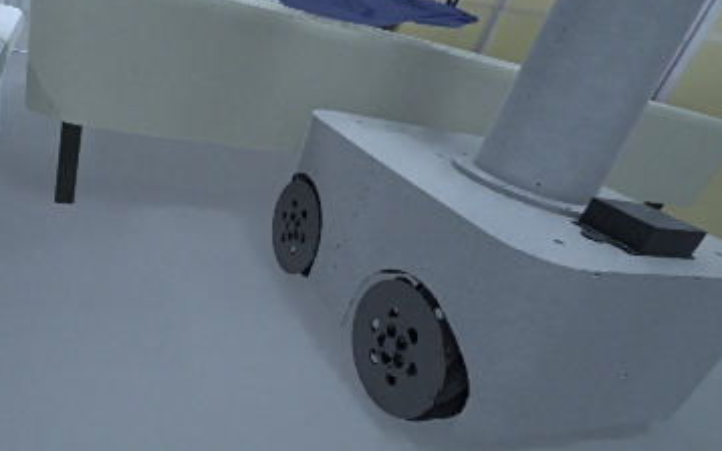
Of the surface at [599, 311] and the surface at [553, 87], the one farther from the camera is the surface at [553, 87].
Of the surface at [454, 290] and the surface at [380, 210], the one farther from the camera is the surface at [380, 210].
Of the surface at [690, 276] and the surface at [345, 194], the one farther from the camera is the surface at [345, 194].
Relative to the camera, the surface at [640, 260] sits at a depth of 710 mm.
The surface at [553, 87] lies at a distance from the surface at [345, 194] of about 321 mm.
